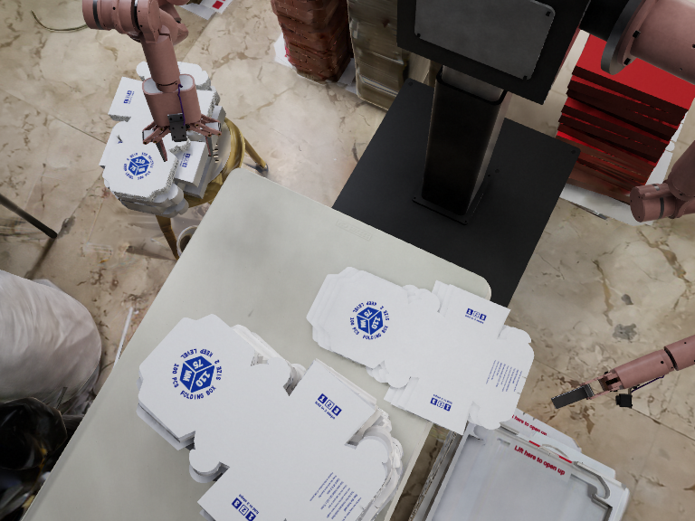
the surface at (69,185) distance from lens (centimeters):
218
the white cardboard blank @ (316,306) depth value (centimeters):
122
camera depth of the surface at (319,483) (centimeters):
86
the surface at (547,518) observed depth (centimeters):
144
